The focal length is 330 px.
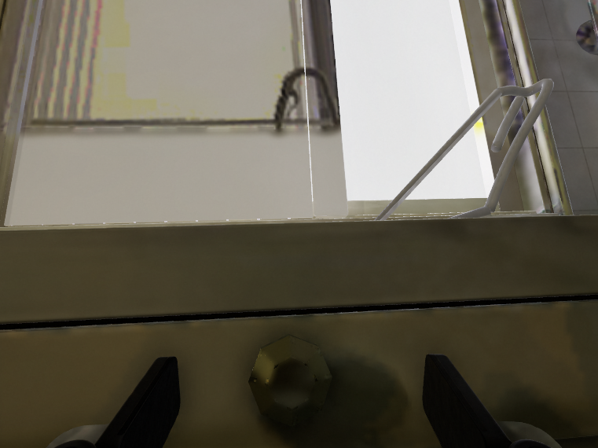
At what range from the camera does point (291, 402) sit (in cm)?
11.2

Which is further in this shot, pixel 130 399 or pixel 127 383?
pixel 127 383

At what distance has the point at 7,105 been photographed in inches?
19.76

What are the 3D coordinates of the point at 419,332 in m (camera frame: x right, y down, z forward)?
(0.055, 0.049, 0.152)

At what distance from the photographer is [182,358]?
0.142 meters

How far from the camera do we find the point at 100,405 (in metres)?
0.135

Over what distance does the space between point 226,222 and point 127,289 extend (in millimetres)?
340

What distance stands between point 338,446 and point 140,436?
86mm

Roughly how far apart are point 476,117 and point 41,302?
0.317 meters

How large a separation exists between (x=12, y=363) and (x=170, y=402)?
8.1 cm

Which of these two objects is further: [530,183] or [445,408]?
[530,183]

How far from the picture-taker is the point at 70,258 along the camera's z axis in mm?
148

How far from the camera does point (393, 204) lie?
0.276m

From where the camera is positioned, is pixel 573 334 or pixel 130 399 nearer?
pixel 130 399

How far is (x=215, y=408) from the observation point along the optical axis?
5.45 inches

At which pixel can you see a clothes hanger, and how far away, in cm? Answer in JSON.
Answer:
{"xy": [489, 208], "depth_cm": 24.6}

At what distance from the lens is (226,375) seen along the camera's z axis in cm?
14.2

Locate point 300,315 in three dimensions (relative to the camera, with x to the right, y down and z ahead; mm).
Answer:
(1, 41, 151)
